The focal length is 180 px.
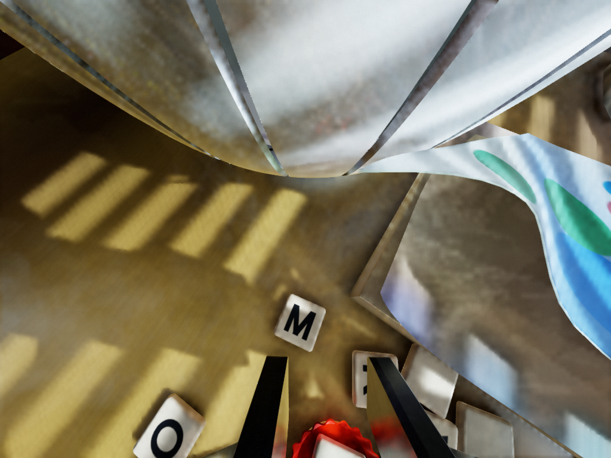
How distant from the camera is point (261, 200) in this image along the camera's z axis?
0.359 feet

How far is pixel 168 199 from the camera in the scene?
0.11 m

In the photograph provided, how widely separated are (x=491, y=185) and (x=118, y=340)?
18.7 cm

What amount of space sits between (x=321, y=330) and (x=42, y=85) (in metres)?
0.28

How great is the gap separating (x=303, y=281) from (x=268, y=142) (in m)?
0.07

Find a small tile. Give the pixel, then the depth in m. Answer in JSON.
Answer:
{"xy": [305, 321], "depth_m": 0.082}

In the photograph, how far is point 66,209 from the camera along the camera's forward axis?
0.351 ft

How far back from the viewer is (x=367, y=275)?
0.08 meters

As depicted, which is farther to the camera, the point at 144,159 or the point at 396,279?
the point at 144,159

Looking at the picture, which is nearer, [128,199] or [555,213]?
[555,213]

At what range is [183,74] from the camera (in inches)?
1.03

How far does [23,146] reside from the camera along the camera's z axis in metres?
0.12

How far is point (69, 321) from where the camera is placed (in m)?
0.09

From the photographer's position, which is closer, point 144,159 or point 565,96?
point 144,159

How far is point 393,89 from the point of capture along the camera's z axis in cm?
2.7

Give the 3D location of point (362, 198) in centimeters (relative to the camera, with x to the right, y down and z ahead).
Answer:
(3.4, -1.9, 11.0)

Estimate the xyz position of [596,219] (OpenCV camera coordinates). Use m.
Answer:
(0.121, -0.004, 0.076)

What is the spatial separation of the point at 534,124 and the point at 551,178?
95mm
